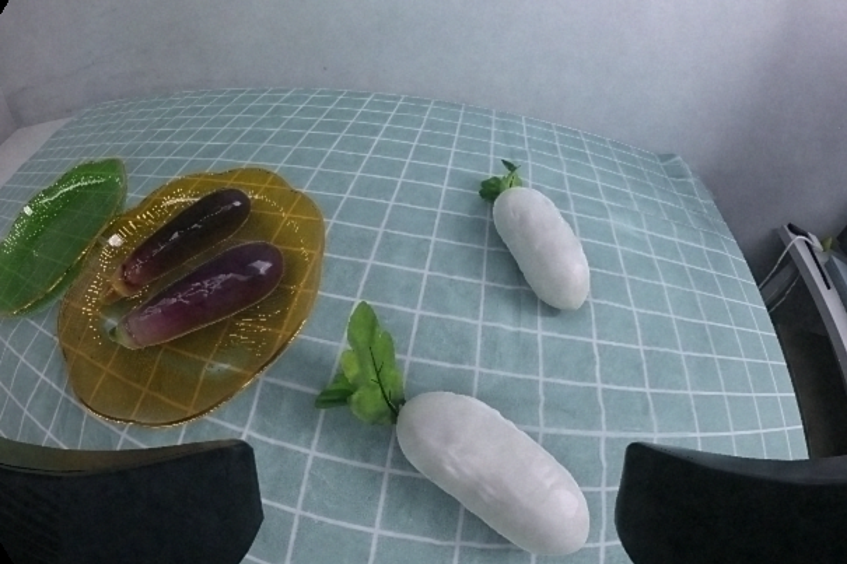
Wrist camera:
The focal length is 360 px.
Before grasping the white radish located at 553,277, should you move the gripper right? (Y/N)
Y
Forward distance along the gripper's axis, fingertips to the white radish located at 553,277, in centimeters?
18.7 cm
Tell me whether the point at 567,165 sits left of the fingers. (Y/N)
N
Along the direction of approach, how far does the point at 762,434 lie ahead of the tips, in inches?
6.4 in
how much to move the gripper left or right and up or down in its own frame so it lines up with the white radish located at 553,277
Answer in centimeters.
right: 8.0 cm and up: 6.2 cm
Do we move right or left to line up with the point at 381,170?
left
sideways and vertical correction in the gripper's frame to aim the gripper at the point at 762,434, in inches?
right: 11.6 in and down: 3.4 in
